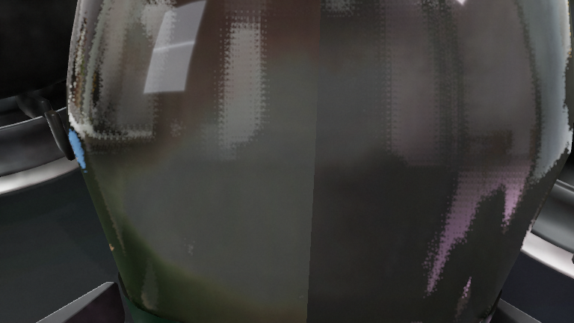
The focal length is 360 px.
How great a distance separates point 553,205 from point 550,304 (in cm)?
5.8

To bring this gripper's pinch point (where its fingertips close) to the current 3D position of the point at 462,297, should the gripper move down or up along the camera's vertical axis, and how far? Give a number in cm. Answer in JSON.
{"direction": "up", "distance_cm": 2.1}

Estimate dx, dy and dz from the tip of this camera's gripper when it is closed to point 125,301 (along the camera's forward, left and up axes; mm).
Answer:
(86, 86, -33)

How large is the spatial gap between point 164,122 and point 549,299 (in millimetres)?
229

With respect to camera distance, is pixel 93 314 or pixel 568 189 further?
pixel 568 189

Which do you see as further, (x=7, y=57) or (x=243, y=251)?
(x=7, y=57)

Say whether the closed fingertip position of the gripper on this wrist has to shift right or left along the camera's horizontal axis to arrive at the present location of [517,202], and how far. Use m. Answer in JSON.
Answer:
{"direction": "right", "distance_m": 0.026}

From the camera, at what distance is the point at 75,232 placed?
0.232 m

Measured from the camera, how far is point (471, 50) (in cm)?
3.6

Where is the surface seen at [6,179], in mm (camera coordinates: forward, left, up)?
(269, 207, -13)

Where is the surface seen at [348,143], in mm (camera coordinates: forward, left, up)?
(39, -7, 2)

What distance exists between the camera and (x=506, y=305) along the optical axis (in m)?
0.089

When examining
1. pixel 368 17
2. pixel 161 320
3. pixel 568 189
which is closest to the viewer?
pixel 368 17

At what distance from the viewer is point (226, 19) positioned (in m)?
0.036

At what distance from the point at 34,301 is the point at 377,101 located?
0.733 ft

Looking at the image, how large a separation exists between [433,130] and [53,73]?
0.309 m

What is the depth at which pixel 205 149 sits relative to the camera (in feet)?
0.130

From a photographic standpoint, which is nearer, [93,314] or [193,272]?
[193,272]

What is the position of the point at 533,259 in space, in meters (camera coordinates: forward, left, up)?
(0.215, -0.145, -0.058)

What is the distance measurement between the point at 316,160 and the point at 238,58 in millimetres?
13

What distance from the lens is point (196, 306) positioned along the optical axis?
55mm

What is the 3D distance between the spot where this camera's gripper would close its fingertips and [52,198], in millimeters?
231

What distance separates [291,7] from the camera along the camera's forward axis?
0.035m

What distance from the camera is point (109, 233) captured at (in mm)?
53

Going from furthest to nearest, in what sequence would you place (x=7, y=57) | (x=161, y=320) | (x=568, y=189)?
(x=7, y=57) → (x=568, y=189) → (x=161, y=320)

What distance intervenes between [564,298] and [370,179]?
0.711 ft

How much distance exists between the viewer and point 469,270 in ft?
0.161
